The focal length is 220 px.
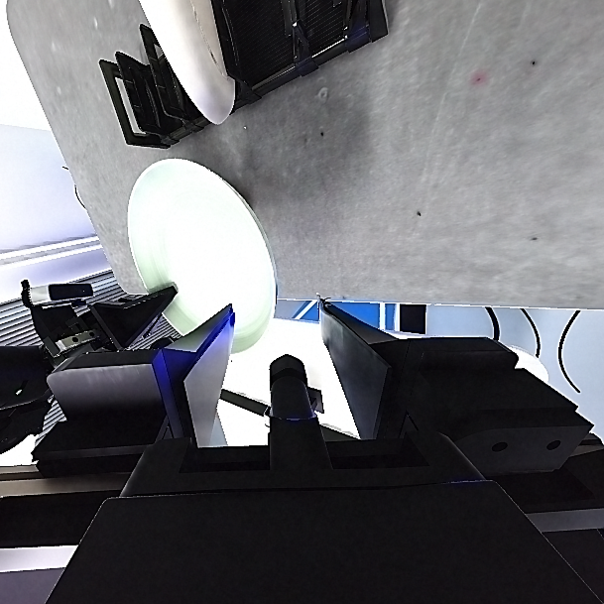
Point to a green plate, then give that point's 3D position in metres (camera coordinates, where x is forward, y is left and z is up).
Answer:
[188, 255], at (0.223, 0.131, 0.057)

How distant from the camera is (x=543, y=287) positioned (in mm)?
288

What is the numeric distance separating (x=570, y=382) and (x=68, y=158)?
1.880 meters

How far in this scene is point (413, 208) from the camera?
0.941 ft

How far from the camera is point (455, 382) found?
2.43 inches

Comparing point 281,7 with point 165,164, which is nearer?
point 165,164

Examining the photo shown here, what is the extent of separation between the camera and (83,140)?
1.413ft

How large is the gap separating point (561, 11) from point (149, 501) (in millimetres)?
386

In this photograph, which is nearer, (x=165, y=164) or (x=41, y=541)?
(x=41, y=541)

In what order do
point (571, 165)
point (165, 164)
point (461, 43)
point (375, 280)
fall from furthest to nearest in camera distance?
point (375, 280), point (571, 165), point (461, 43), point (165, 164)

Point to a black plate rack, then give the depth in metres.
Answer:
(335, 7), 0.202 metres

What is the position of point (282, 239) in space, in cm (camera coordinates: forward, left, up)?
(37.0, 4.5, 11.9)

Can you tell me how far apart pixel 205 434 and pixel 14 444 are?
0.355 meters

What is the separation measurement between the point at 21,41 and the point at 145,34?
1.931ft

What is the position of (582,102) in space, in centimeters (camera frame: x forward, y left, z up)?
(20.7, -23.7, 18.0)

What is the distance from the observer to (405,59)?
0.715 feet

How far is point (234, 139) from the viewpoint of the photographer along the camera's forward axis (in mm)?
313

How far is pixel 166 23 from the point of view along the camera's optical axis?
0.417 ft

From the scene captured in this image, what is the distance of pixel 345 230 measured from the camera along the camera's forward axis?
0.327 meters
